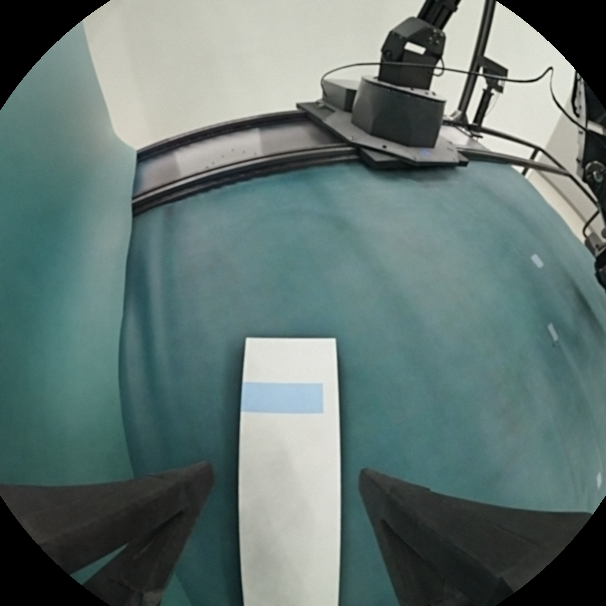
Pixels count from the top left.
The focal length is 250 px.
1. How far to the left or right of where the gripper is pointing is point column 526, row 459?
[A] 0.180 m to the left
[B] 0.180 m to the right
B
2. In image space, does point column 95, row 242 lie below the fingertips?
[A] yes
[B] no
B
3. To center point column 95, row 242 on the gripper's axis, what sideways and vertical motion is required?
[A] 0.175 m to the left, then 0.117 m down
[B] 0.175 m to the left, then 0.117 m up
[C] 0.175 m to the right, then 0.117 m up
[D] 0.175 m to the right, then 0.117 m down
B
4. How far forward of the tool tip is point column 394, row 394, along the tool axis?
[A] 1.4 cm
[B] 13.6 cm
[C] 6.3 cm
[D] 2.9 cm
C
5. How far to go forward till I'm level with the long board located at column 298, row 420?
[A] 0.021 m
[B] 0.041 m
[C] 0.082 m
B
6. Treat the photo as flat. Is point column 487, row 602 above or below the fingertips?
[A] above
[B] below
B
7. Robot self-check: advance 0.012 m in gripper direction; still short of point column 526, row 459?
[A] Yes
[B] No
A
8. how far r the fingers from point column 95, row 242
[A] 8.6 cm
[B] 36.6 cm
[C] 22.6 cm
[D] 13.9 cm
C
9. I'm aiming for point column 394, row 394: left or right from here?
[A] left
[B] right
B
